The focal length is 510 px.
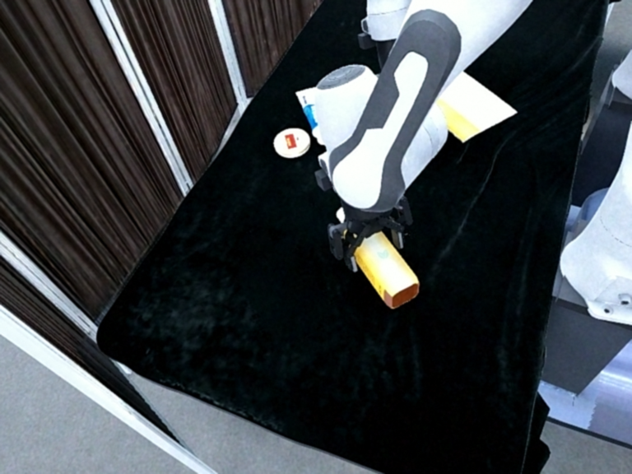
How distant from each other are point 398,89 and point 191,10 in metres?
1.24

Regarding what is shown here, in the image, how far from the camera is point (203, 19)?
5.302ft

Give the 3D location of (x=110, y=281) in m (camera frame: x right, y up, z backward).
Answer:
(-0.582, -0.125, -1.449)

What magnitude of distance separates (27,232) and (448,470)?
100.3 centimetres

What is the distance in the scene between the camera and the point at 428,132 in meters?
0.63

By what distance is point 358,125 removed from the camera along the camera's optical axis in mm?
561

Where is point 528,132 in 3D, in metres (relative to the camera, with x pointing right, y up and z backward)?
(0.440, 0.217, -1.057)

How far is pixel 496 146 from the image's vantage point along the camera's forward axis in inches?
41.05

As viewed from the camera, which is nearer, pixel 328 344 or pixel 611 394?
pixel 328 344

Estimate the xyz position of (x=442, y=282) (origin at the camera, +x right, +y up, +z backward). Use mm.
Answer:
(217, -78, -877)

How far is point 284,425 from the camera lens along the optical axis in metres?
0.77

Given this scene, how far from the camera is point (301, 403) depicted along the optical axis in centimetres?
78.4

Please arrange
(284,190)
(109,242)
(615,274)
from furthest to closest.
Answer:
(109,242) → (284,190) → (615,274)

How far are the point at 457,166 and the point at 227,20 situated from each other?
1.08 metres

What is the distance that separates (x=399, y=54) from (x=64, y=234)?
1.04m

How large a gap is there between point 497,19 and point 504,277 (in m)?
0.51

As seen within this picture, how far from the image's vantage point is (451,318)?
837 millimetres

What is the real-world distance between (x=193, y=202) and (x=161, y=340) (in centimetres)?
30.3

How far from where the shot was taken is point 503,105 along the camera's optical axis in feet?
3.62

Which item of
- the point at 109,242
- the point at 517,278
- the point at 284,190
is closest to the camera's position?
the point at 517,278

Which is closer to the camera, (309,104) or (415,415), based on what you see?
(415,415)

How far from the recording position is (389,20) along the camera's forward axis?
35.41 inches

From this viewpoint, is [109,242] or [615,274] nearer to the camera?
[615,274]
